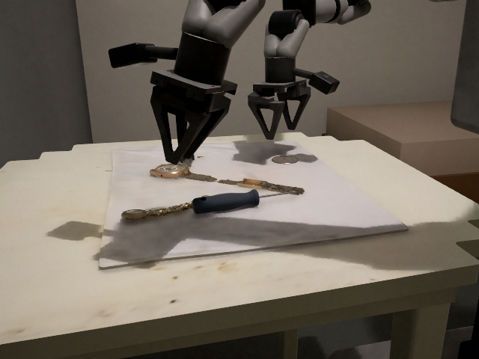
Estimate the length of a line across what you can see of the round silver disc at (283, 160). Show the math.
True size ≈ 5.1 cm
Edges: (271, 160), (298, 160)
Size in pixels = 298 - 271 = 27 px
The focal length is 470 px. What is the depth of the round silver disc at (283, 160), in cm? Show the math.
Depth = focal length × true size / size in pixels = 470 × 5.1 / 27 = 88.8 cm
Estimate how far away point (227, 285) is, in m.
0.504
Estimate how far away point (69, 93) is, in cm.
204.8
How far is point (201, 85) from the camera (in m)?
0.497
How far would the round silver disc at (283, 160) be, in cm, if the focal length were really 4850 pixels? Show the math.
Depth = focal length × true size / size in pixels = 4850 × 5.1 / 27 = 916.1 cm
